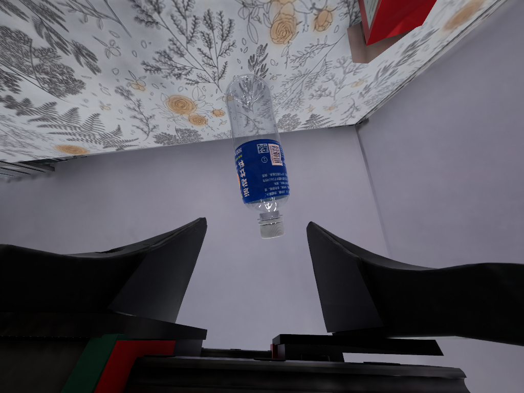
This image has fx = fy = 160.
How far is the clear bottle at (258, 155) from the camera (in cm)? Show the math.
Actual size: about 18.2 cm
Opposite edges: (243, 74), (271, 224)
Apparent size = sqrt((271 - 243)^2 + (224 - 74)^2) = 153 px
Depth = focal length * actual size / apparent size = 160 * 18.2 / 153 = 19.0 cm
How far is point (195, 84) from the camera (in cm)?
20.8
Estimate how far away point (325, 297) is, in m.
0.107
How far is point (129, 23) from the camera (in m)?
0.138
